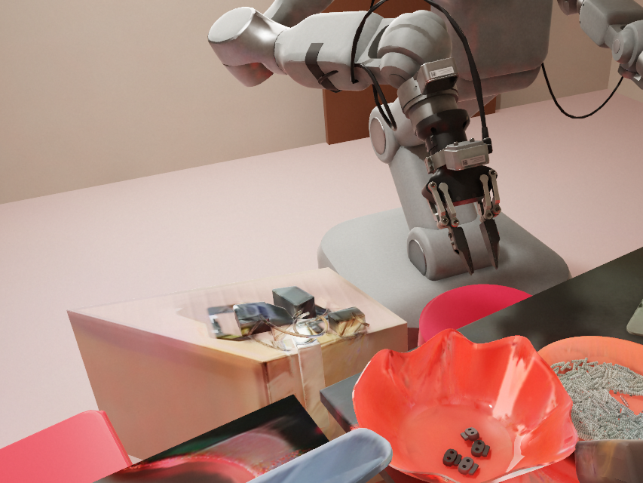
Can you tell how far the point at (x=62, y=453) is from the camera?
about 1.02 metres

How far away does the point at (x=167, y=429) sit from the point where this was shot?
about 1.43 metres

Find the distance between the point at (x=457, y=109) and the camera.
about 0.81 metres

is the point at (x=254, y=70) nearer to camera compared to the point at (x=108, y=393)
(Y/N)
Y

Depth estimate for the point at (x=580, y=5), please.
about 1.46 metres

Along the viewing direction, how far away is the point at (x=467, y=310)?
about 1.29 metres

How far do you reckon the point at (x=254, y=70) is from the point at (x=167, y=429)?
about 0.81 metres

